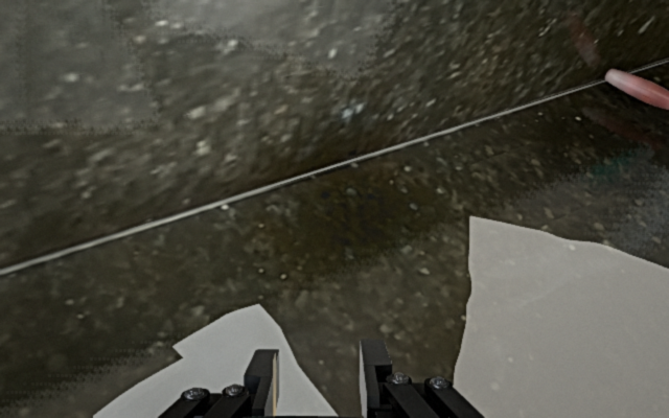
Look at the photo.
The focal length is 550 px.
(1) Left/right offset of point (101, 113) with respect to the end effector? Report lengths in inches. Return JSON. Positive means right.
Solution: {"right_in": -5.2}
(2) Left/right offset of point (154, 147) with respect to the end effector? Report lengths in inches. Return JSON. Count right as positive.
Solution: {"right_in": -4.6}
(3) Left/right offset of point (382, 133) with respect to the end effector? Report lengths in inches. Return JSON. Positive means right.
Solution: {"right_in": 1.9}
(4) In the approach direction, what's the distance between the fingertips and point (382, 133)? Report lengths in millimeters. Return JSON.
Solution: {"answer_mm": 340}
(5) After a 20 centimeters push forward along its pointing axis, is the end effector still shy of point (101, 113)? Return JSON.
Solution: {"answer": false}
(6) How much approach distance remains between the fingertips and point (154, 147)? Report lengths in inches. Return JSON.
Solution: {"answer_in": 8.2}
